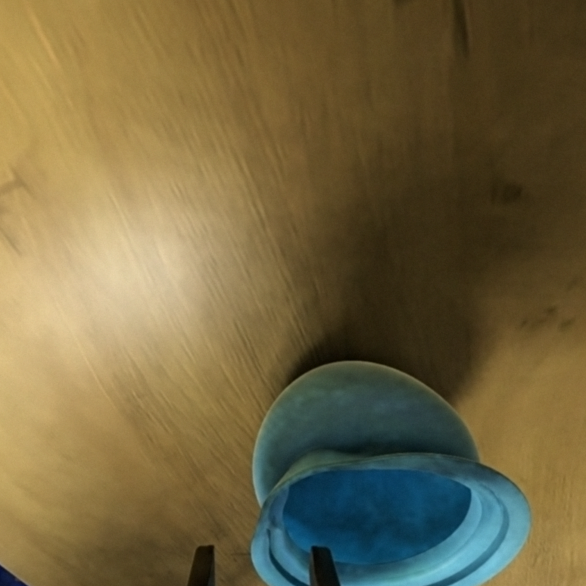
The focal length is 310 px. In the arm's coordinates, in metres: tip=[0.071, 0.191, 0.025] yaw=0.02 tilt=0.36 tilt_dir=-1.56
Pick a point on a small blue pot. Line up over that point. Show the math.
Small blue pot: at (340, 486)
Spot straight below the gripper: (262, 544)
Gap right in the picture: about 0.047 m
Gap up in the picture: about -0.046 m, ignoring height (the point only appears above the landing spot because of the viewpoint)
Picture right, in the arm's axes = (cos(yaw), sin(yaw)) = (cos(0.02), sin(0.02)) = (1.000, 0.020)
Picture up, in the arm's axes = (-sin(yaw), cos(yaw)) = (-0.020, 1.000)
Move = gap right * picture right + gap up * picture up = 0.047 * (1.000, 0.020) + (-0.046) * (-0.020, 1.000) = (0.048, -0.045) m
Target = tip + move = (0.071, 0.191) + (0.048, -0.045) = (0.119, 0.146) m
Distance to move = sqrt(0.048^2 + (-0.045)^2) = 0.066 m
Lined up already (within 0.02 m)? 0.066 >= 0.02, so no
